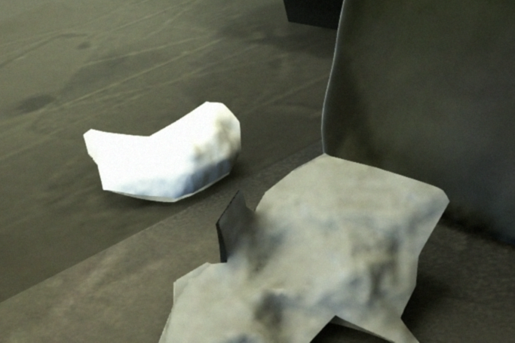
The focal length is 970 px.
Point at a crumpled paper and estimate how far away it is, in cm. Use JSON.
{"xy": [200, 135], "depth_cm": 88.7}
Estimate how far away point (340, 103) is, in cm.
82.4
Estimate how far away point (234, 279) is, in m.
0.671
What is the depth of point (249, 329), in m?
0.621
